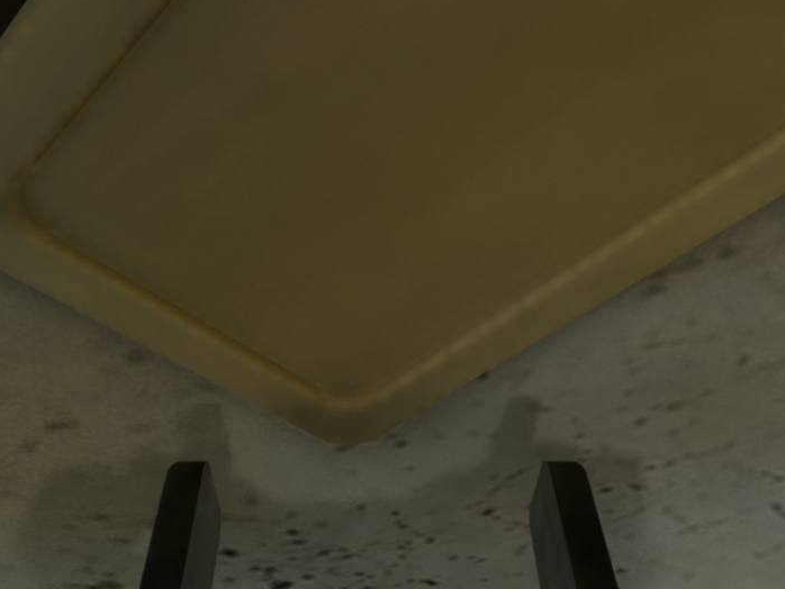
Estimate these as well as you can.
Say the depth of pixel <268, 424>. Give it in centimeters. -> ~13.9 cm
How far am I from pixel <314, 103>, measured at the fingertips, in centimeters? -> ~6.8 cm
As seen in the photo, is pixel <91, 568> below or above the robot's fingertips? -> below
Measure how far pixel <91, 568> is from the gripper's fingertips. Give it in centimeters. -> ~9.5 cm
